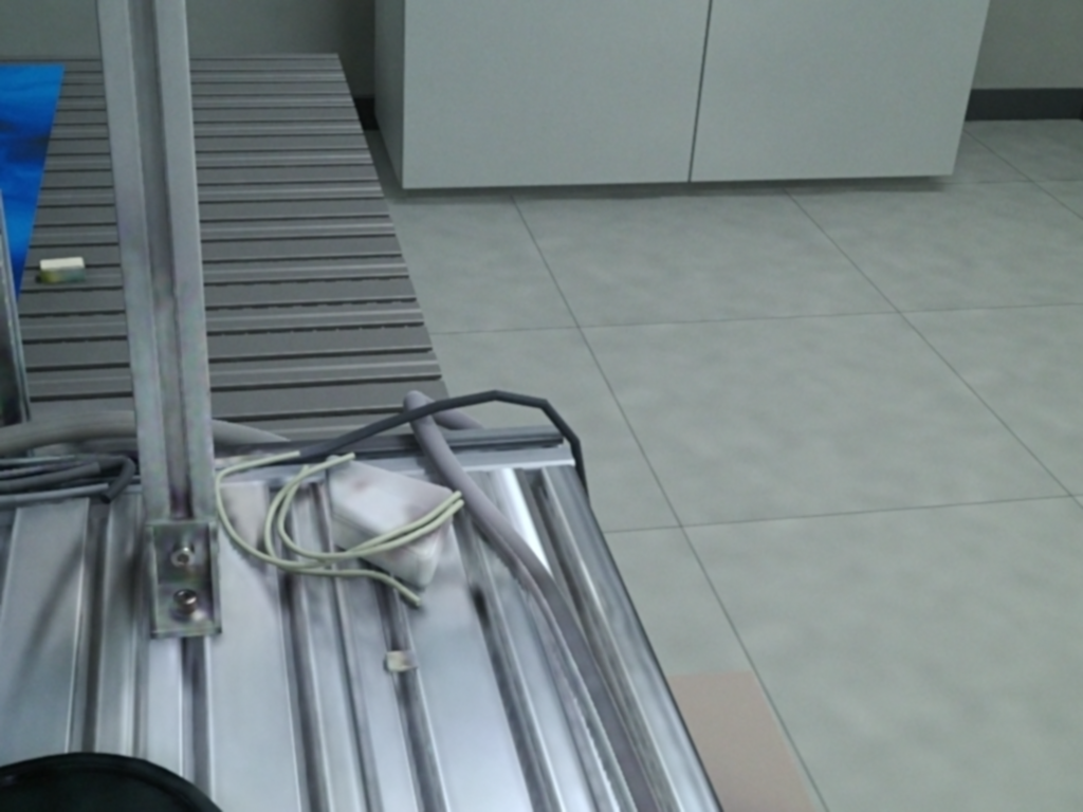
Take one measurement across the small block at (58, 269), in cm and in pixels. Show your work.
Actual size: about 3.1 cm
Endpoints: (40, 271), (84, 268)
Size in the image = sqrt((84 - 40)^2 + (271 - 268)^2) = 44 px
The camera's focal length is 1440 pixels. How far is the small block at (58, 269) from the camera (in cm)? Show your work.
Depth = focal length * actual size / size in the image = 1440 * 3.1 / 44 = 101.5 cm
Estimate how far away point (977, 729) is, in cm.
166.5
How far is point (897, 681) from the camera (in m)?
1.729
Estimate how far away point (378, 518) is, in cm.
62.5
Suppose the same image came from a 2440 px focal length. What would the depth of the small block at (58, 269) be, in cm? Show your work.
Depth = focal length * actual size / size in the image = 2440 * 3.1 / 44 = 171.9 cm
